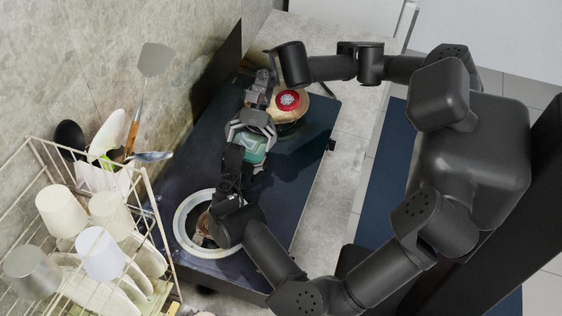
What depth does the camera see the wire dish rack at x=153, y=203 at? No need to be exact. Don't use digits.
Eighty-two centimetres

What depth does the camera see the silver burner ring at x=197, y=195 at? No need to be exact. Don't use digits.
One hundred twenty-two centimetres

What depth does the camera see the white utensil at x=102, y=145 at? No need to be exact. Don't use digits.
Ninety centimetres

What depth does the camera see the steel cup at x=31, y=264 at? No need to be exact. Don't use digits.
Seventy centimetres

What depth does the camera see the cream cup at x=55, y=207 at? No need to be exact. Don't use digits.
Seventy-six centimetres

